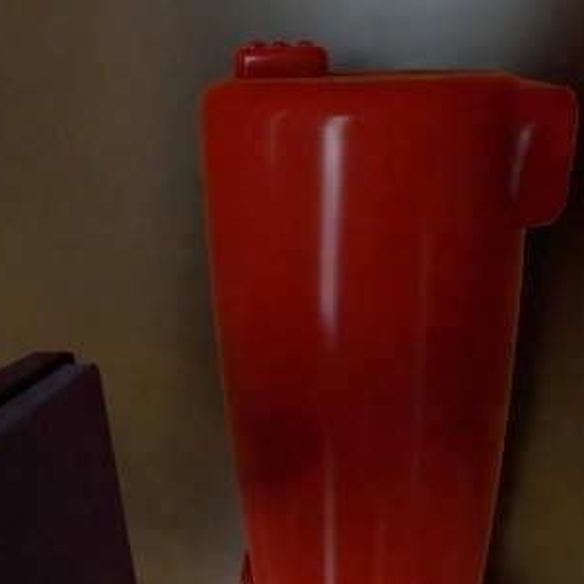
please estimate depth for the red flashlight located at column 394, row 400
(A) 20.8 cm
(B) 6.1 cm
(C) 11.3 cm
B
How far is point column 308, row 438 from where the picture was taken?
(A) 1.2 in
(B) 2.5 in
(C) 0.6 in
B
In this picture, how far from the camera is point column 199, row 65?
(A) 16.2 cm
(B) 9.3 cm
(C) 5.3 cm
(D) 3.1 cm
B
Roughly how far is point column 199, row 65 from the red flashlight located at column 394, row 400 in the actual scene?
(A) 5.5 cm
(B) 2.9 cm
A
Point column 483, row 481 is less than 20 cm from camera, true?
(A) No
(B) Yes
B
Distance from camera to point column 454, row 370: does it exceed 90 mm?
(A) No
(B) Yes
A
